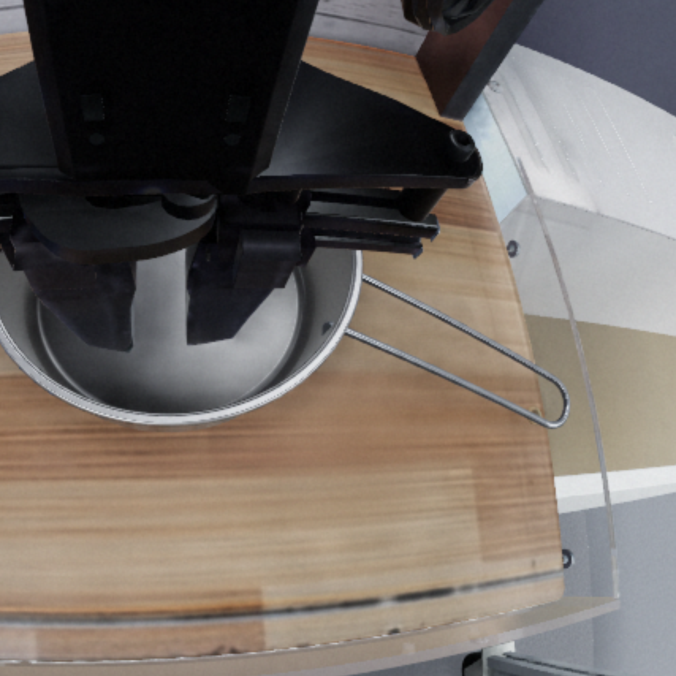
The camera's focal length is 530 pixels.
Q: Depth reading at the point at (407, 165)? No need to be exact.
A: 8 cm from the camera.
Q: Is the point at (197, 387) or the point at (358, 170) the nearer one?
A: Should be the point at (358, 170).
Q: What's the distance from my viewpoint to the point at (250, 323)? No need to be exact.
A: 16 cm.
